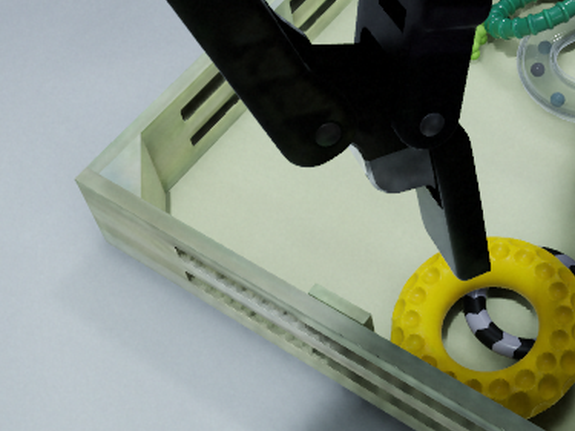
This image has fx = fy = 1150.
Q: does the point at (345, 233) exceed 920 millimetres in distance from the camera
A: No
B: Yes
A: A
Q: does the point at (198, 100) exceed 300 millimetres in distance from the camera
A: Yes
B: No
A: A
Q: does the point at (384, 345) exceed 200 millimetres in distance from the camera
A: No
B: Yes
A: B
Q: does the point at (528, 233) exceed 400 millimetres in distance from the camera
A: No
B: Yes
A: B
